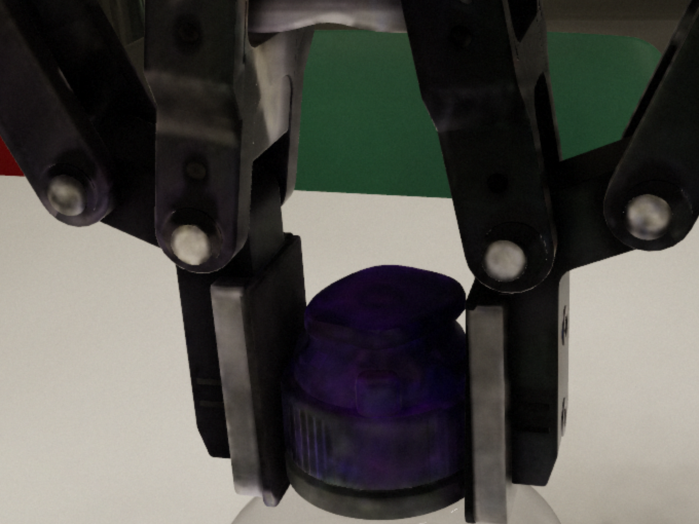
[request] What's the depth of the point at column 309, row 122 in this frame? Give it in centimeters.
[reply] 137.1
[request] Need depth of the point at column 567, row 192 from the camera. Give it in centimeters.
[reply] 15.3
[request] Next, the distance between the point at column 227, row 138 and the point at column 517, row 438. Give it in centimeters.
[reply] 5.9
[request] What's the camera's distance to the point at column 227, row 138? Give it in centimeters.
[reply] 15.7
[request] Give the depth of the point at column 351, row 379 relative to the camera. Give it in centimeters.
[reply] 16.8
[request] I'm trying to figure out if the point at column 560, row 61 or the point at column 163, row 194 is closer to the camera. Which?
[reply] point at column 163, row 194
[request] How far is the point at column 517, row 438 from where the picture was taken? Give it in centimeters.
[reply] 16.9
